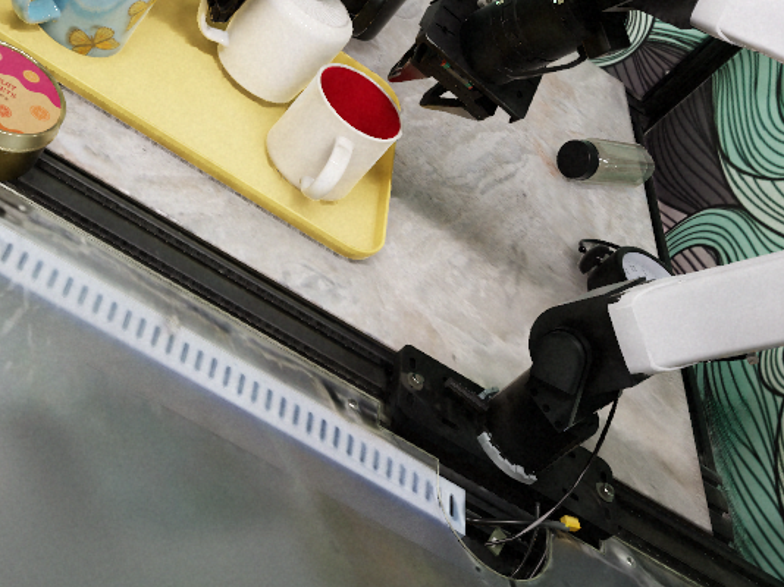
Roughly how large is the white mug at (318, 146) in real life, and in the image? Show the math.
Physical size ≈ 11.4 cm
Endpoints: (287, 181), (377, 83)
Size in the image = √((377 − 287)² + (181 − 83)²) = 133 px
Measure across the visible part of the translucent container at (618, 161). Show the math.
Physical size ≈ 5.1 cm
Endpoints: (615, 187), (621, 141)
Size in the image = √((621 − 615)² + (187 − 141)²) = 46 px
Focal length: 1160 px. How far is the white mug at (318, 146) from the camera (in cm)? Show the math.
Depth = focal length × physical size ÷ size in the image = 1160 × 11.4 ÷ 133 = 99.4 cm
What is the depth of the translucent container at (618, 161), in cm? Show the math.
Depth = focal length × physical size ÷ size in the image = 1160 × 5.1 ÷ 46 = 128.6 cm
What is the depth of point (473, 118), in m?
0.87
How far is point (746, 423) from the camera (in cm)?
111.1
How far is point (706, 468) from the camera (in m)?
1.03
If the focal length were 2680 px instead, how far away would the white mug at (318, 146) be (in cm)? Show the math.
Depth = focal length × physical size ÷ size in the image = 2680 × 11.4 ÷ 133 = 229.7 cm
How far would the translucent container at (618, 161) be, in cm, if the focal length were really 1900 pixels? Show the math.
Depth = focal length × physical size ÷ size in the image = 1900 × 5.1 ÷ 46 = 210.7 cm
